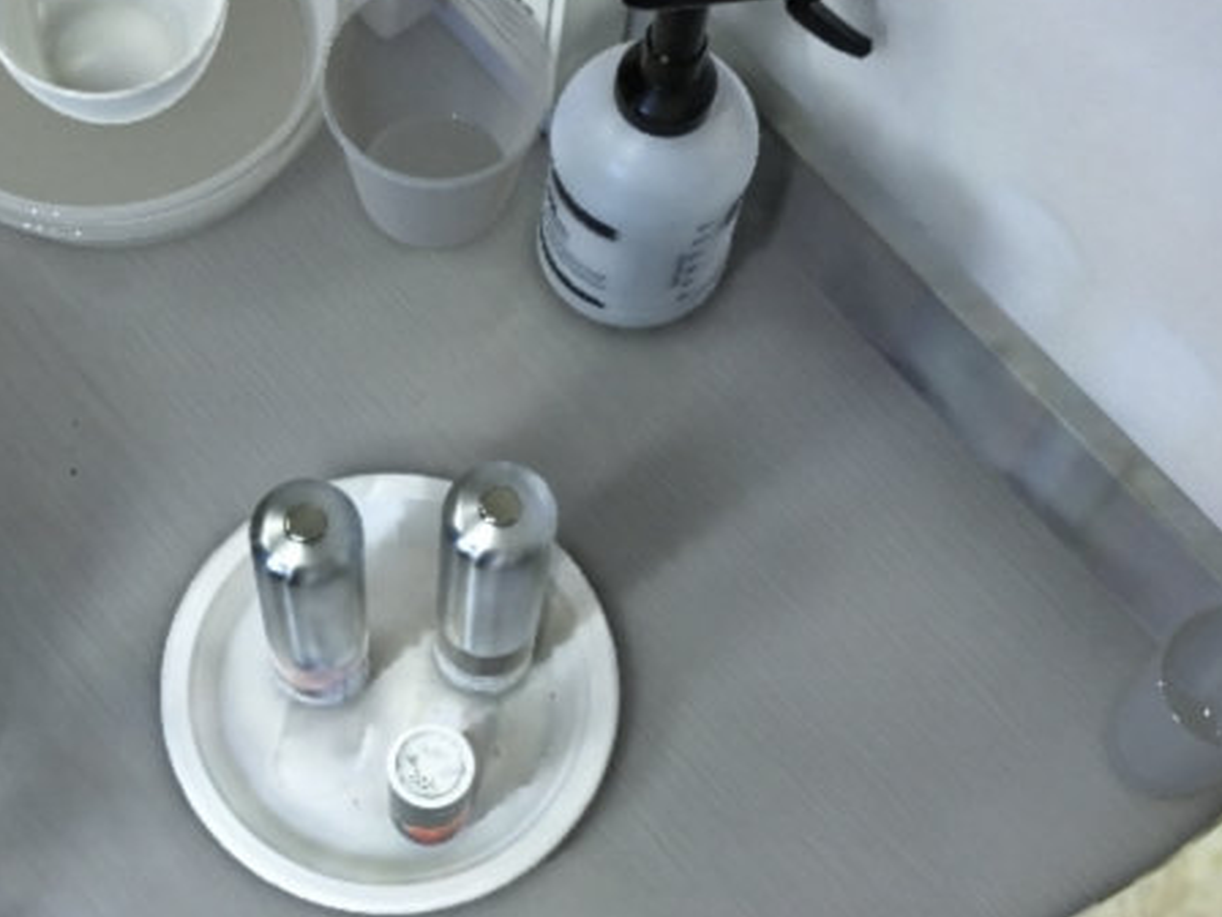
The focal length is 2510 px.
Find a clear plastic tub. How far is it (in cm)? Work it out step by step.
Position in the image: (429, 156)
Endpoints: (325, 50), (526, 154)
Apparent size = sqrt((526 - 325)^2 + (154 - 50)^2) = 226 px
Real size ≈ 11.7 cm
Distance from the camera = focal length * real size / apparent size = 2510 * 11.7 / 226 = 129.9 cm
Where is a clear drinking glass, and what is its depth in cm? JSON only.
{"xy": [1187, 689], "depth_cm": 124.7}
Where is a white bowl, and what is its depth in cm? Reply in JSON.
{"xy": [135, 9], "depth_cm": 136.5}
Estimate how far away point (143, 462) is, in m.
1.321
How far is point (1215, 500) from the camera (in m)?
1.168
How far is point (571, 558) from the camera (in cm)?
129.5
